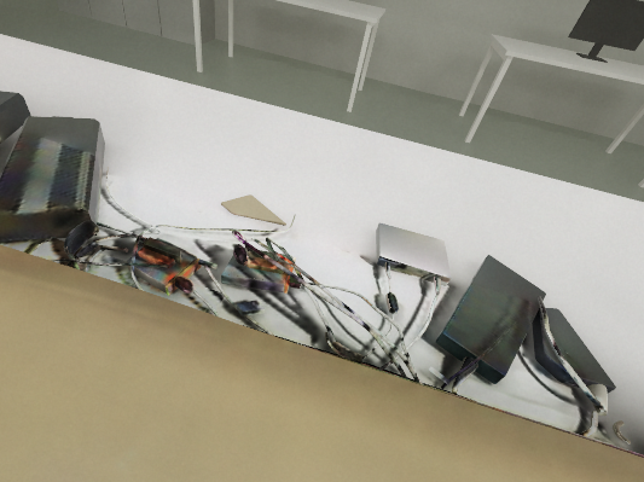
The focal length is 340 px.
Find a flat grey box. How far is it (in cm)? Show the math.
Position in the image: (400, 254)
Endpoints: (375, 242), (449, 264)
Span in the image = sqrt((449 - 375)**2 + (264 - 242)**2) = 77 px
Real span ~ 12.6 cm
Distance = focal length * real span / span in the image = 340 * 12.6 / 77 = 55.6 cm
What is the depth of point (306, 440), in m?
0.333
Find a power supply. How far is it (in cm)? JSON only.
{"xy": [38, 170], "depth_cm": 52.1}
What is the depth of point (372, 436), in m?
0.344
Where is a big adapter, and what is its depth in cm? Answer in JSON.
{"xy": [495, 302], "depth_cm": 50.5}
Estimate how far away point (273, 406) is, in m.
0.352
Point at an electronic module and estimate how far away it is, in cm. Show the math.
Position in the image: (156, 250)
Endpoints: (153, 284), (177, 246)
Span in the image = sqrt((177 - 153)**2 + (284 - 246)**2) = 45 px
Real span ~ 6.0 cm
Distance = focal length * real span / span in the image = 340 * 6.0 / 45 = 45.3 cm
